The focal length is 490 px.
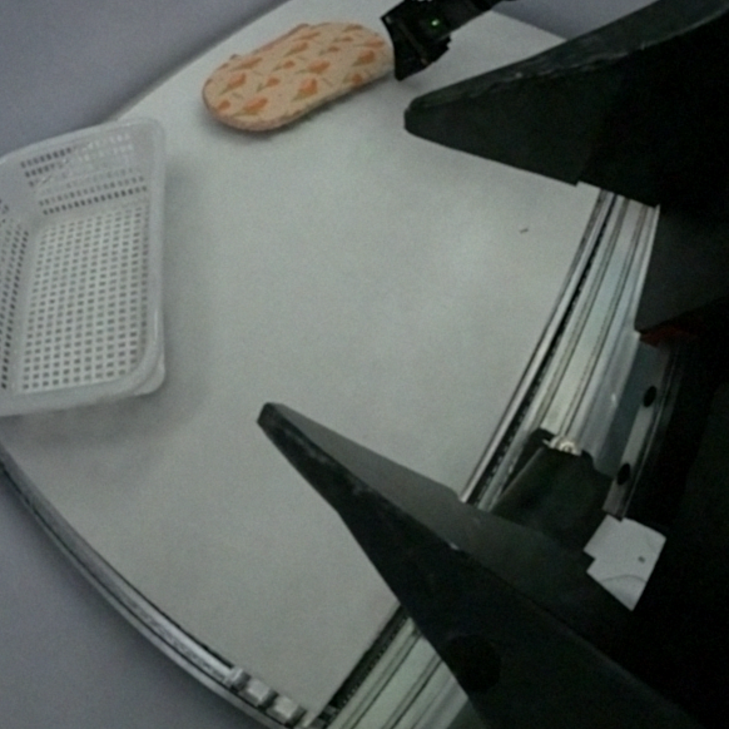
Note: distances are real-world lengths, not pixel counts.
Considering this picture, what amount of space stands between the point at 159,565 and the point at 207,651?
0.10 m

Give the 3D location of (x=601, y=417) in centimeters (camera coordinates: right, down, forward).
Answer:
(24.7, 6.5, 47.1)

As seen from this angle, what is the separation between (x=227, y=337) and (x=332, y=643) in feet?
1.06

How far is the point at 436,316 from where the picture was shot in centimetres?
51.7

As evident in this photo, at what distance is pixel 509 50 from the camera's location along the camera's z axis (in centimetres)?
71.6

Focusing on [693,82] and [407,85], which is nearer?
[693,82]

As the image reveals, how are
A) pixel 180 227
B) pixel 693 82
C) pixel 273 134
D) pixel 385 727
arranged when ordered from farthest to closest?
1. pixel 273 134
2. pixel 180 227
3. pixel 385 727
4. pixel 693 82

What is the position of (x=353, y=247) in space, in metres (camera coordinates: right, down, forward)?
(-0.013, -0.135, 0.548)

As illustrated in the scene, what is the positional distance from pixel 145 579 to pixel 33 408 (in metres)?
0.19

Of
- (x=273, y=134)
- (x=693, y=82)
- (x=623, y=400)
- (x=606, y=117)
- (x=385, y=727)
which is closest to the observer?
(x=693, y=82)

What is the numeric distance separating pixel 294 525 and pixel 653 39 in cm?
44.3

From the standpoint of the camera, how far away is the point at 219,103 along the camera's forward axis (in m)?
0.59

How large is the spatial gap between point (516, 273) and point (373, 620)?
401 mm

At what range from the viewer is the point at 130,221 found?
55.6cm

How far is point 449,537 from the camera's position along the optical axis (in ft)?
0.23

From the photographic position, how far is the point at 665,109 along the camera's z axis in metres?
0.08

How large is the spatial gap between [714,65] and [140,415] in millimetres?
517

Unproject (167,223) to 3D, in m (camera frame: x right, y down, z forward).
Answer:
(-0.251, -0.167, 0.558)

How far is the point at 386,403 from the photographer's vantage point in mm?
481

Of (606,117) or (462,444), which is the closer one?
(606,117)

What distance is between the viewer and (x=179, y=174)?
0.59 meters

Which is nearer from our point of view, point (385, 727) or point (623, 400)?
point (385, 727)

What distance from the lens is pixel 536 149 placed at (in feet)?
0.37
